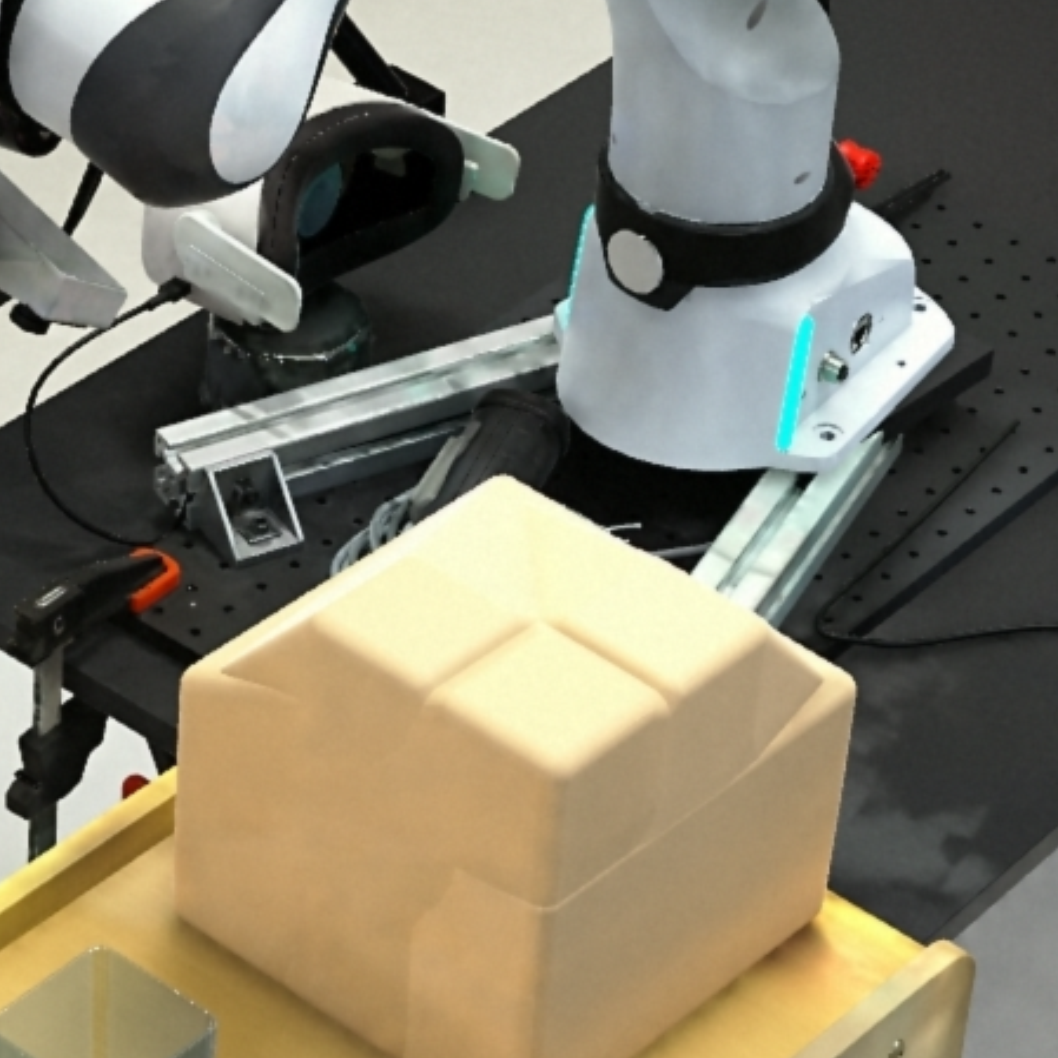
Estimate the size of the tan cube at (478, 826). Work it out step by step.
True size ≈ 21.0 cm
Edge pixels: (346, 1027), (657, 557)
Size in the image = √((657 - 346)² + (1027 - 557)²) = 564 px
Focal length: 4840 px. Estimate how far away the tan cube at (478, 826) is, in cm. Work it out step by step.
Depth = focal length · true size / size in the image = 4840 · 21.0 / 564 = 180.2 cm
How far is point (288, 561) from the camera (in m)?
2.466
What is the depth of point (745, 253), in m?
2.403
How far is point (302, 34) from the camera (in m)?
1.901
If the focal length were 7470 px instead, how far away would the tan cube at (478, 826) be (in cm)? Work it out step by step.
Depth = focal length · true size / size in the image = 7470 · 21.0 / 564 = 278.1 cm
